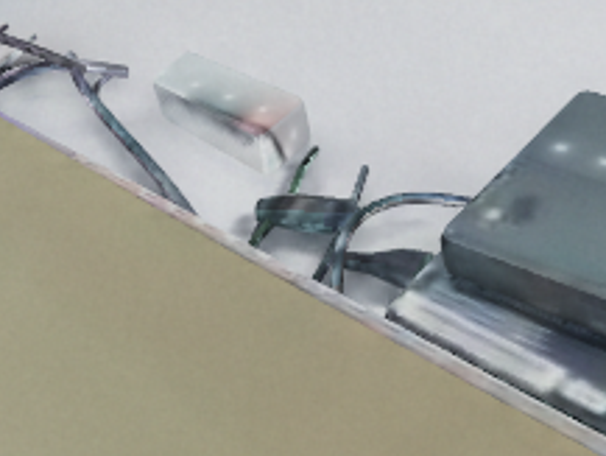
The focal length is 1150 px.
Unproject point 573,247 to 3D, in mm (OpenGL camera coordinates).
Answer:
(76, -5, -318)

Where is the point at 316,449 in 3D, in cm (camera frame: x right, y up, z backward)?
(0.3, -5.4, -28.2)

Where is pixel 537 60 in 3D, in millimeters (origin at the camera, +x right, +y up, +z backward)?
(107, 77, -524)

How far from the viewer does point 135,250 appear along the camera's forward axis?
0.361m

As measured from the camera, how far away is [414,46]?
21.78 inches

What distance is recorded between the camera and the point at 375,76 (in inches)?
21.14

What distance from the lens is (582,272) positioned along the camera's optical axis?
309 millimetres

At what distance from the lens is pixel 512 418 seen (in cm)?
27.8

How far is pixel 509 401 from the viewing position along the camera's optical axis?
0.285m

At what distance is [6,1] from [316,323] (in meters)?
0.422

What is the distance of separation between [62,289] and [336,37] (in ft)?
0.865

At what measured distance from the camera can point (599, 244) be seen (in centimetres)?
31.7

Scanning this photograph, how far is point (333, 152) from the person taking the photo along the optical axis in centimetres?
49.3

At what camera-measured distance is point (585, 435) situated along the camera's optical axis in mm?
271
